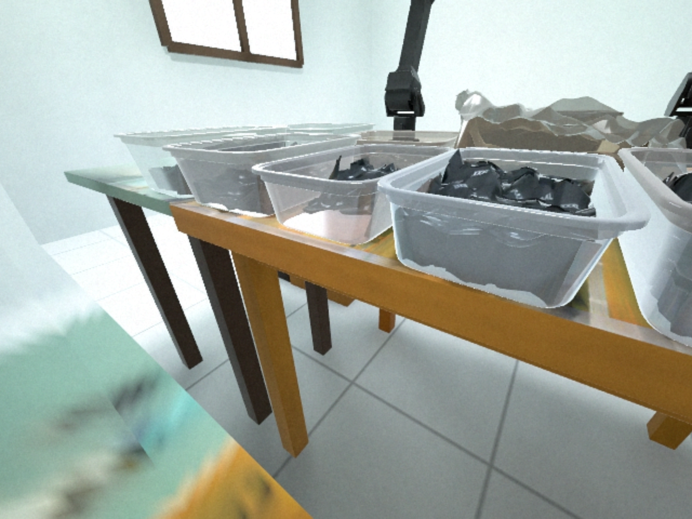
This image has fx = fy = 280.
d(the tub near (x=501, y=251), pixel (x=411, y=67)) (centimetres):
69.1
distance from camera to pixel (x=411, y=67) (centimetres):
64.1
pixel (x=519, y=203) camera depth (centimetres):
16.8
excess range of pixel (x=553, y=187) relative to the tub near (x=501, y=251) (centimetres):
6.9
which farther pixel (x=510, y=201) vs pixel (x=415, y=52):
pixel (x=415, y=52)
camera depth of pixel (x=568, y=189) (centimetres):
18.0
